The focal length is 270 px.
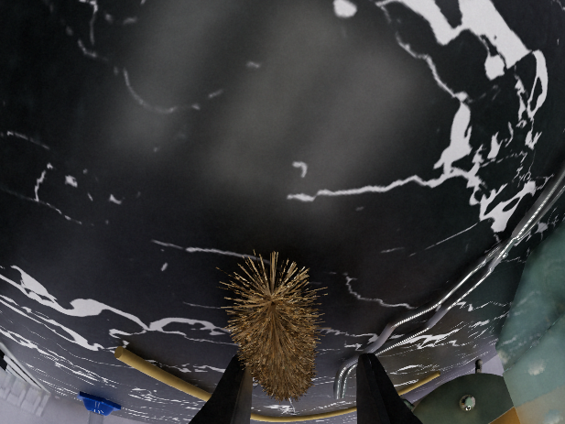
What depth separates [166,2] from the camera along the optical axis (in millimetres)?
35

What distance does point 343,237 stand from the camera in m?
0.07

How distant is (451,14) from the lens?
39mm

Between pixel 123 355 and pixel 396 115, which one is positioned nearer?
pixel 396 115

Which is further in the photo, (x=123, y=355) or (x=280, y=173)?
(x=123, y=355)

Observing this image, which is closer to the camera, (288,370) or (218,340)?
(288,370)

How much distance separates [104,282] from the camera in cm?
7.7

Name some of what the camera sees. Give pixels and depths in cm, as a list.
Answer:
- tan tube (150, 368): 11.6 cm
- brown test tube brush (281, 339): 7.2 cm

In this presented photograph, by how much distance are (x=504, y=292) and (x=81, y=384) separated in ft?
1.17

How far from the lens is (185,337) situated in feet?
0.34

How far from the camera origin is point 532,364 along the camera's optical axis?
0.10 meters

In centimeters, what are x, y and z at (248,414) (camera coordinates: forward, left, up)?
(9.1, 1.6, -8.6)

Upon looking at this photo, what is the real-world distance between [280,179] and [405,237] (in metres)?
0.05

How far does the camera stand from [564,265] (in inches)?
3.10

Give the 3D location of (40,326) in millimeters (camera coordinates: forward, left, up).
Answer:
(99, 137, -67)

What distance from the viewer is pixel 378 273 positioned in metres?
0.09

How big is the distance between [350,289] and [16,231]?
0.12 metres

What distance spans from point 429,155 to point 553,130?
0.06 meters
